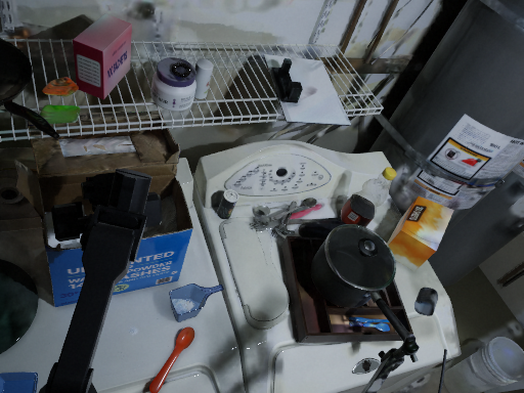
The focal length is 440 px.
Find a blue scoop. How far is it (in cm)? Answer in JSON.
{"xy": [193, 299], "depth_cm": 108.9}
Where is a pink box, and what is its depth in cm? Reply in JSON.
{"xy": [108, 53], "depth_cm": 93.9}
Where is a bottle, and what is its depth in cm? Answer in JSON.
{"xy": [362, 210], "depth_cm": 131.9}
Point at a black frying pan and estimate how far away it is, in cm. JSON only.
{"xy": [15, 58], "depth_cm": 96.5}
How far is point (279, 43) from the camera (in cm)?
137.2
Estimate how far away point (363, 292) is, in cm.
105.9
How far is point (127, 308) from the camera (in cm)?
103.4
